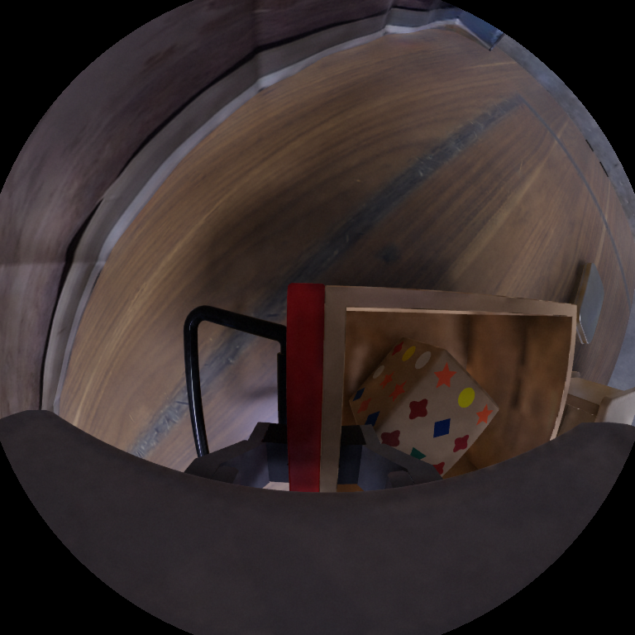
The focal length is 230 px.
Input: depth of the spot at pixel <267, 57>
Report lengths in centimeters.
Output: It's 12 centimeters away.
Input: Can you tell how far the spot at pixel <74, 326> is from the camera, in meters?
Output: That's 0.16 meters.
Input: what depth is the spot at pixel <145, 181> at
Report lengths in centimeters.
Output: It's roughly 14 centimeters from the lens.
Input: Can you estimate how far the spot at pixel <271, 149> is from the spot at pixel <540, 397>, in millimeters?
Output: My estimate is 249 millimeters.
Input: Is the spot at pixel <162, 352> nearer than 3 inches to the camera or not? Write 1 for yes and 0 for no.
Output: 0
